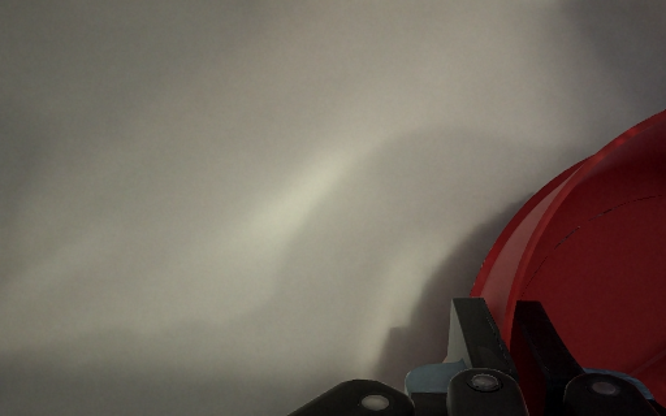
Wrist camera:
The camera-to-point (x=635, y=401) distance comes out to 0.118 m.
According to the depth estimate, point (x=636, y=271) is 0.201 m from the camera.
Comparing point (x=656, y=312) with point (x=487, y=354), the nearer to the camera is point (x=487, y=354).
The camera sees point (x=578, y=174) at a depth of 0.150 m.
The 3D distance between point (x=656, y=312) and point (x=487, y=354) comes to 0.081 m.
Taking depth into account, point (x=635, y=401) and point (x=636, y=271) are 0.090 m apart.
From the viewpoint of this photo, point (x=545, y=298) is 0.201 m away.
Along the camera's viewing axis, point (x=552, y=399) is 0.130 m out.
